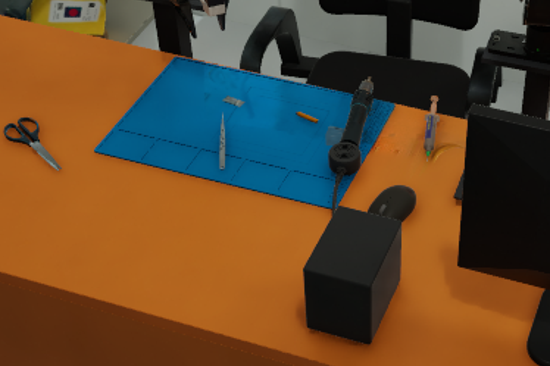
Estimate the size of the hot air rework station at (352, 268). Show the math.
True span ≈ 18.4 cm
Opposite edges: (334, 334), (368, 213)
Span in pixels = √((368 − 334)² + (334 − 213)²) = 126 px
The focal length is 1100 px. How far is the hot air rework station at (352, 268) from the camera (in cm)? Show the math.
Depth = focal length × true span / span in pixels = 1100 × 18.4 / 126 = 160.6 cm
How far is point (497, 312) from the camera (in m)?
1.674
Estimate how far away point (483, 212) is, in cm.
151.8
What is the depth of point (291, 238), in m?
1.779
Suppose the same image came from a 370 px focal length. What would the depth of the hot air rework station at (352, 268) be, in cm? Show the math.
Depth = focal length × true span / span in pixels = 370 × 18.4 / 126 = 54.0 cm
